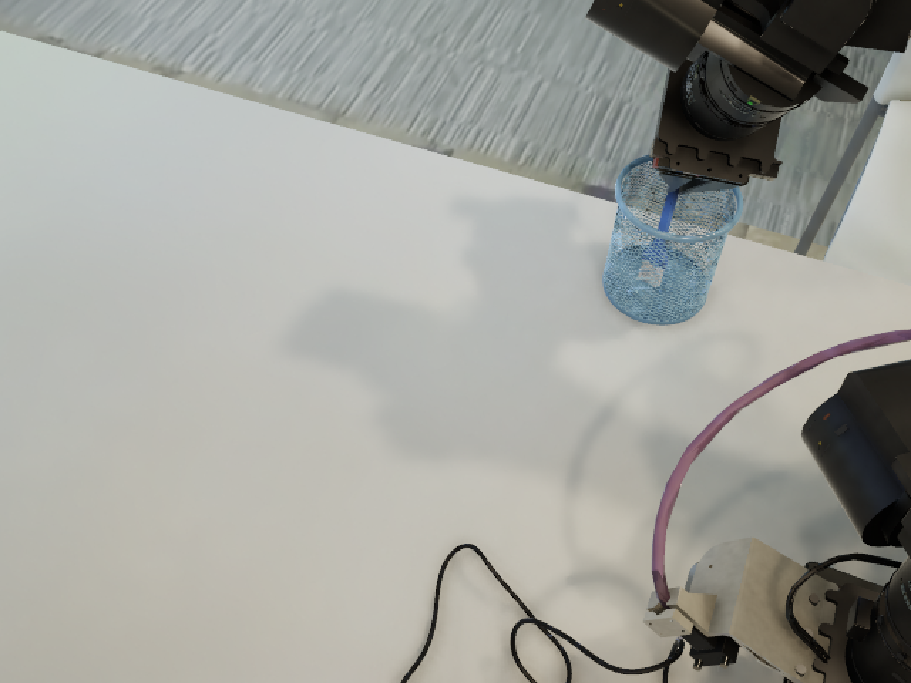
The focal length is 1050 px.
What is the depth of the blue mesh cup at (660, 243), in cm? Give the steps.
True size ≈ 7.8 cm
Edge pixels: (613, 227), (717, 264)
Size in pixels = √((717 - 613)² + (264 - 227)²) = 110 px
Depth = focal length × true size / size in pixels = 1050 × 7.8 / 110 = 74.5 cm
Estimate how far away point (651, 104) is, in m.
2.628
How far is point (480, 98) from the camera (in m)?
2.619
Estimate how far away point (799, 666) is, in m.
0.509
